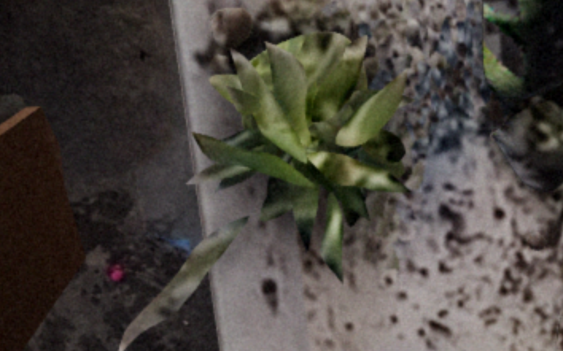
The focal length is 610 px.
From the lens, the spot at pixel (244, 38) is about 0.187 m away.
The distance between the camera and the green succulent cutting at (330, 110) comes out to 0.176 m.
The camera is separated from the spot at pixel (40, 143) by 0.086 m.
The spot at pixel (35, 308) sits 0.082 m from the camera.
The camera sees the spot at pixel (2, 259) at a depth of 0.075 m.
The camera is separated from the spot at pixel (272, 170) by 0.165 m.
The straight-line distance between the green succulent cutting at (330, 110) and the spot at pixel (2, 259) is 0.114 m.
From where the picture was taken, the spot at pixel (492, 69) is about 0.186 m away.
